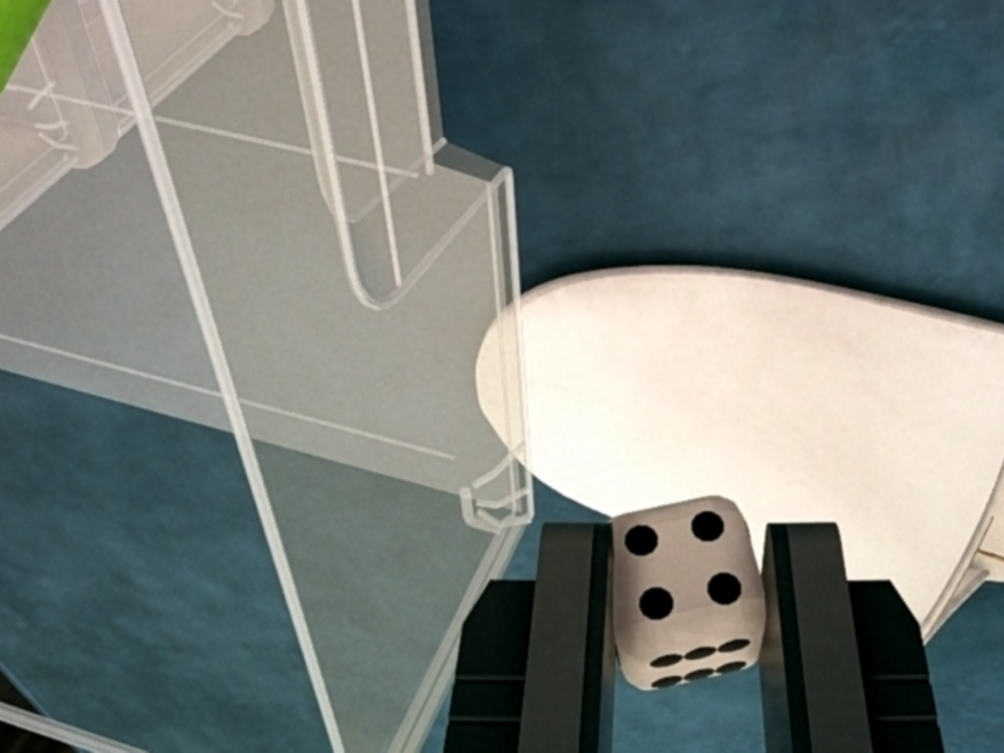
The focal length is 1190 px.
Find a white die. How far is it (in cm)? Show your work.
Location: (702, 581)
Endpoints: (665, 504), (701, 678)
Size in pixels = sqrt((701 - 665)**2 + (678 - 504)**2) = 178 px
True size ~ 1.9 cm
Distance from the camera = focal length * true size / size in pixels = 1190 * 1.9 / 178 = 12.7 cm
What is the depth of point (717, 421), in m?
0.316
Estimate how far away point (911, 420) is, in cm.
29.5
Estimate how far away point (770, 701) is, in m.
0.116
